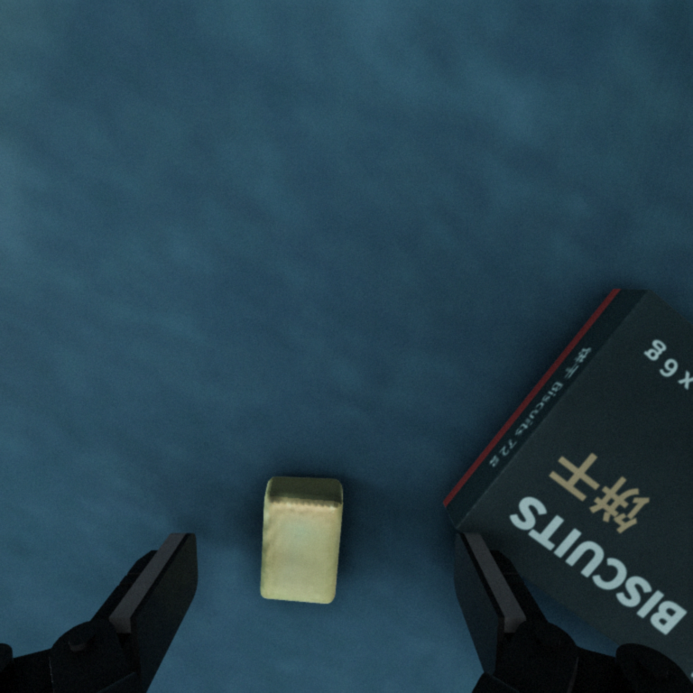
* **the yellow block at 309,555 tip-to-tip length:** 4 centimeters
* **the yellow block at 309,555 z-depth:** 13 centimeters
